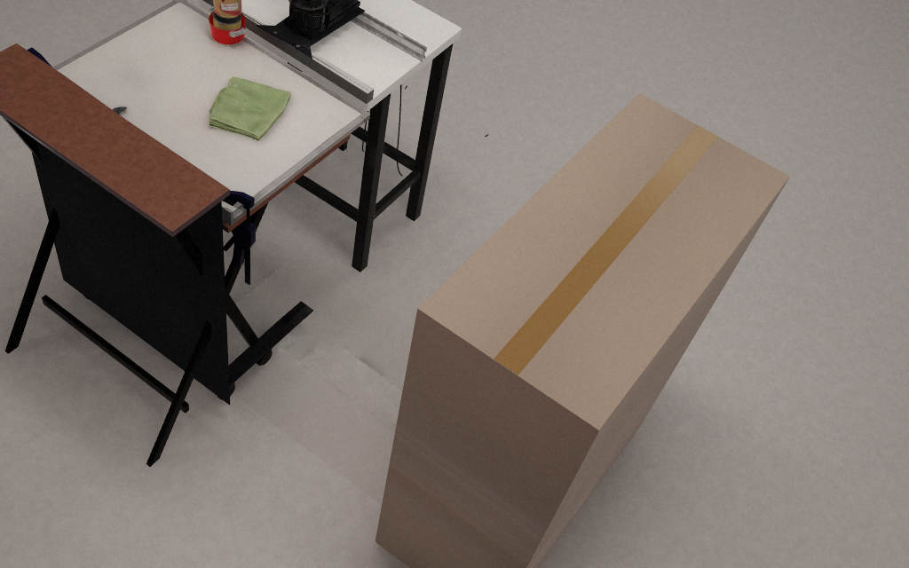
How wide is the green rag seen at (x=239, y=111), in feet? 0.5 ft
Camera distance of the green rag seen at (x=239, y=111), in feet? 7.1 ft
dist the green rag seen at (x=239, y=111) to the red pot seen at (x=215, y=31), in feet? 0.9 ft
